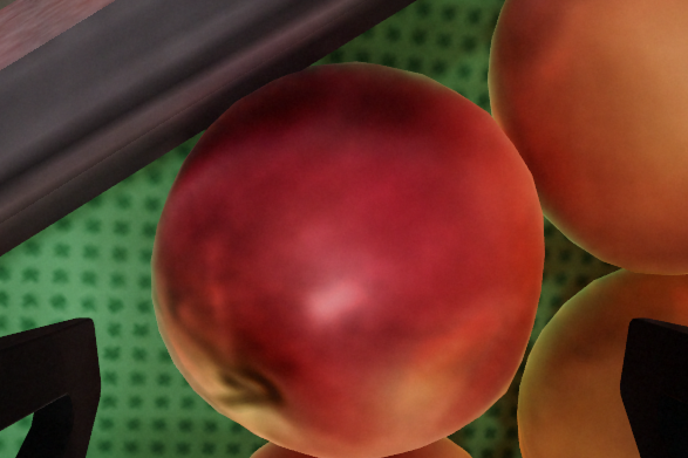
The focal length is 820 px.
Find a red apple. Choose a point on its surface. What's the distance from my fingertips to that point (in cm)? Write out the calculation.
Where the fingertips would meet: pixel (360, 353), depth ≈ 13.6 cm
Red apple: pixel (410, 227), depth ≈ 13.2 cm
Forward = object depth - fingertip depth = 13.2 - 13.6 = -0.4 cm
Right of the fingertips ≈ 0.8 cm
Down from the fingertips ≈ -2.1 cm
Distance = √(forward² + right² + down²) = √((-0.4)² + 0.8² + (-2.1)²) = 2.3 cm
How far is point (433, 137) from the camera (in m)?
0.135
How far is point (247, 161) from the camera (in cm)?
13.5
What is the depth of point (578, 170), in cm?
15.3
